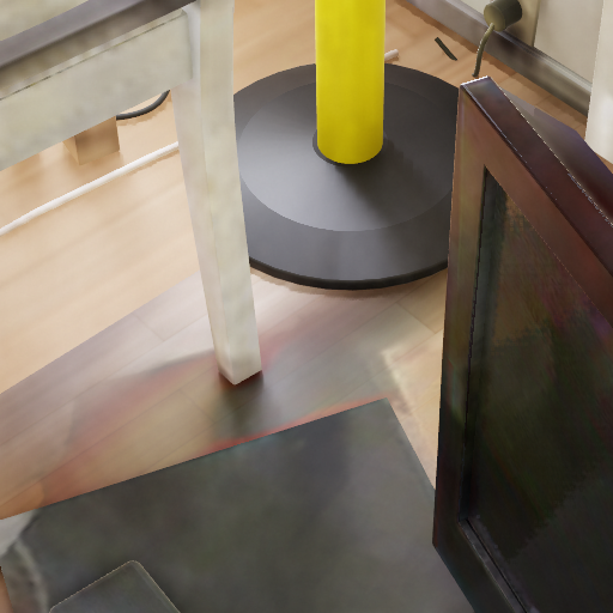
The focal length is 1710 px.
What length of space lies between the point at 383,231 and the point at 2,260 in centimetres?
39.3

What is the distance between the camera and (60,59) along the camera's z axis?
4.128 feet

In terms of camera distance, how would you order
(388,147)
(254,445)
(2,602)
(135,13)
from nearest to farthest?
(135,13)
(2,602)
(254,445)
(388,147)

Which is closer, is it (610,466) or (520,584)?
(610,466)

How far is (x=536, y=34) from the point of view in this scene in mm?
1889

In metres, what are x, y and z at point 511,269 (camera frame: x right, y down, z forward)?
(0.134, -0.024, 1.116)

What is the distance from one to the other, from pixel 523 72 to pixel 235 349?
0.533 meters

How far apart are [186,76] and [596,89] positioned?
1.913ft

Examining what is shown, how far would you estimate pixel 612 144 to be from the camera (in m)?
1.820

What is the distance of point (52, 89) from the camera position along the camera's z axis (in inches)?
50.85

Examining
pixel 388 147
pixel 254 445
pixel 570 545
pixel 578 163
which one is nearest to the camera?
pixel 578 163

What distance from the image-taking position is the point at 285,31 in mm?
2003

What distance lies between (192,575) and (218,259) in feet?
0.917

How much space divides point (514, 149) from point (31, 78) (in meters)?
0.416

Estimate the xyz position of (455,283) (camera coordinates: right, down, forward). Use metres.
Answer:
(0.104, -0.016, 1.190)

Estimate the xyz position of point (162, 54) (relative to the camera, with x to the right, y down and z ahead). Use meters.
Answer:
(-0.114, -0.198, 1.342)

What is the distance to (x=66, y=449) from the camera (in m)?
1.589

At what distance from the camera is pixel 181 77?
137.1 cm

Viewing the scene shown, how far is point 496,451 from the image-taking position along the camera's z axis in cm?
125.5

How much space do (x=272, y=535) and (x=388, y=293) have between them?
0.316 m

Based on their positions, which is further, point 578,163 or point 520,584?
point 520,584

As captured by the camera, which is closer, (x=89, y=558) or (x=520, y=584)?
(x=520, y=584)

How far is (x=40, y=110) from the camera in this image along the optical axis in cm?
129.7
